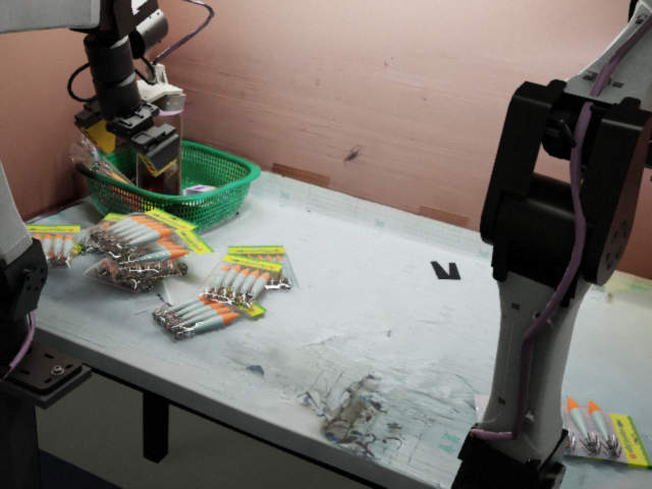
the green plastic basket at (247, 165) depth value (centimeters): 147
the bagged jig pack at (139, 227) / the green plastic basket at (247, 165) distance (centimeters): 36
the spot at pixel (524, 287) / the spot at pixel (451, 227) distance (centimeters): 82
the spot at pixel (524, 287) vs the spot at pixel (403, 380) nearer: spot at pixel (524, 287)
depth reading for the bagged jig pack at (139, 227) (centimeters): 117
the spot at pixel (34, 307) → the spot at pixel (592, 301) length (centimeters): 88
